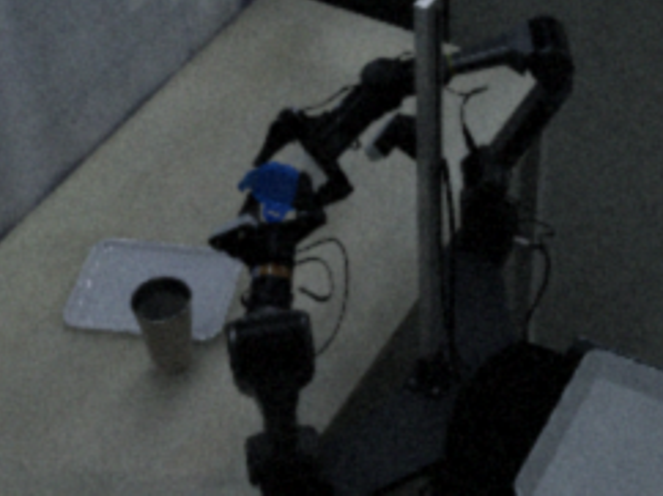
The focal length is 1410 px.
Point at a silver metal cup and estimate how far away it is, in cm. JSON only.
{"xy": [165, 305], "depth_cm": 212.9}
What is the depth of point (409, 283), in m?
2.333
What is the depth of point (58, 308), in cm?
226.8
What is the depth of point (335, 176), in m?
2.068
